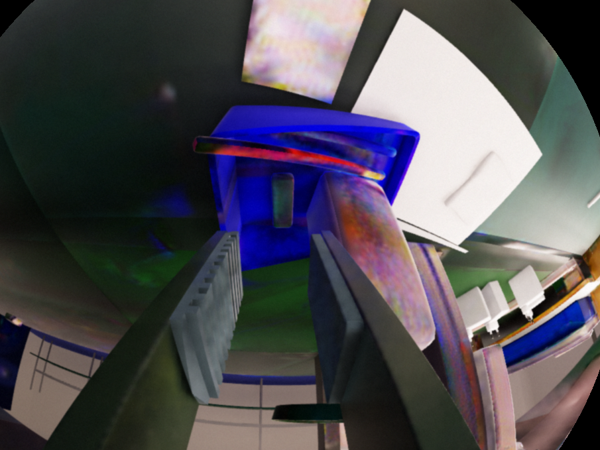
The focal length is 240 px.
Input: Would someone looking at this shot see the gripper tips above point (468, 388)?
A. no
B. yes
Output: B. yes
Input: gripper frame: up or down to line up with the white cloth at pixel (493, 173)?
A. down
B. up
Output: B. up
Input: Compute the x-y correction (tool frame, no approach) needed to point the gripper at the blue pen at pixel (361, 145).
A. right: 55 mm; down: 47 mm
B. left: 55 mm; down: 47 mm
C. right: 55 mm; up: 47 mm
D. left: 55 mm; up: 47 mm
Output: C. right: 55 mm; up: 47 mm
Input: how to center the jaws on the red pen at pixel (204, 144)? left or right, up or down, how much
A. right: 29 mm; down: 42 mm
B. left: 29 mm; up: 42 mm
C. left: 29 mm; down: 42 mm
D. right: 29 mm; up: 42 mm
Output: B. left: 29 mm; up: 42 mm
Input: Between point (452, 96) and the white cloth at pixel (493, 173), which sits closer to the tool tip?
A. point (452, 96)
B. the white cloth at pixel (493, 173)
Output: A. point (452, 96)
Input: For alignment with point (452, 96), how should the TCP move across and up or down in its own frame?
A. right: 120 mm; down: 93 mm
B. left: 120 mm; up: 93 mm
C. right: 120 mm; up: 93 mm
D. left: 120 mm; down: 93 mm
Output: C. right: 120 mm; up: 93 mm
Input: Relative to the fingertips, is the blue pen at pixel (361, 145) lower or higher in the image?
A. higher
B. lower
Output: A. higher
